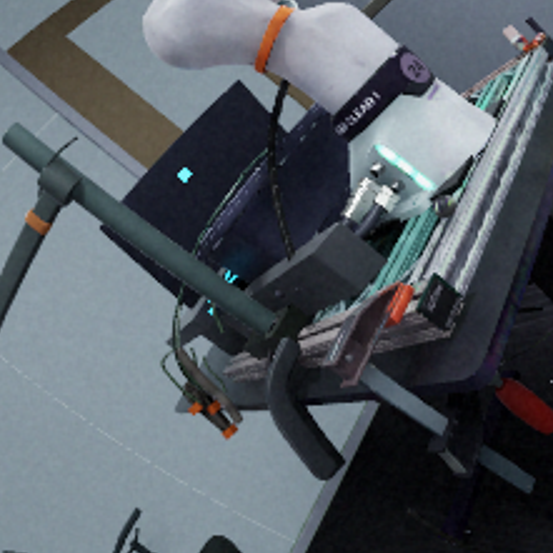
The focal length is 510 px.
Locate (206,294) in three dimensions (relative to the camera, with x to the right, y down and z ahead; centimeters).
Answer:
(-9.0, 2.1, 65.2)

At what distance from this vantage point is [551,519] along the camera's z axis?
1027mm

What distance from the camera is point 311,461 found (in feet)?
1.85

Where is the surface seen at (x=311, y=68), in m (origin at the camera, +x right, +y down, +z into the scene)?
(0.028, -0.218, 0.507)

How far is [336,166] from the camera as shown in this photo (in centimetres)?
73.0

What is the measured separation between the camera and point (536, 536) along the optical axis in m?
1.03

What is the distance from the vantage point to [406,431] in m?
1.90

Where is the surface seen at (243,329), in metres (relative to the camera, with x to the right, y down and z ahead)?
(-0.053, 0.083, 0.820)

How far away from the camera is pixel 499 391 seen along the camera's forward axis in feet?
1.40

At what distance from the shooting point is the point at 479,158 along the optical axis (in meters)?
0.50

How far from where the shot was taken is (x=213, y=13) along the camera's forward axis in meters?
0.48

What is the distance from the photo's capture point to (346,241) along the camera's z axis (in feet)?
1.69
